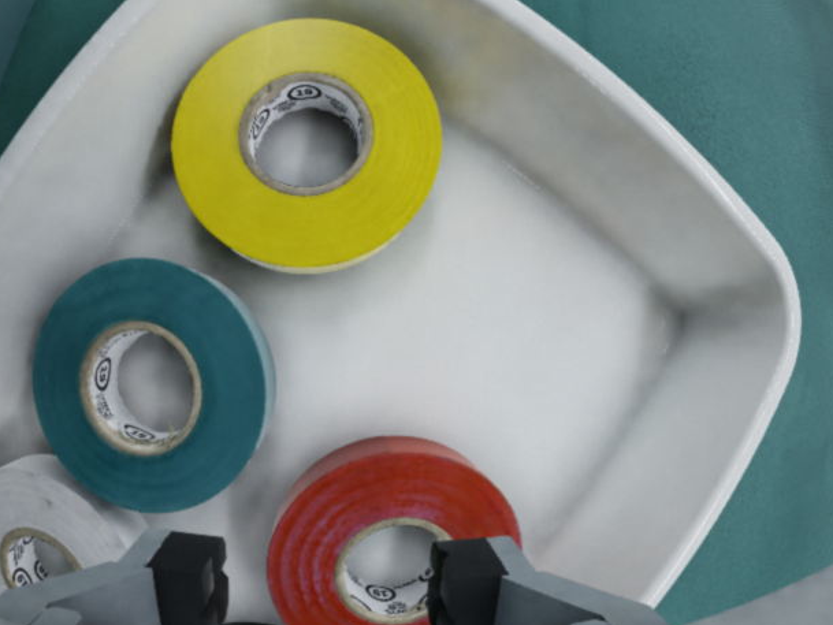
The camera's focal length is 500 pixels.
**Question:** what is distance of the red tape at (405, 484) to the camera
**Answer:** About 12.8 cm from the camera.

**Question:** what is distance of the yellow tape at (231, 138) to the camera
**Answer:** About 12.7 cm from the camera.

**Question:** what is distance of the green tape at (235, 404) to the camera
**Answer:** About 12.5 cm from the camera.

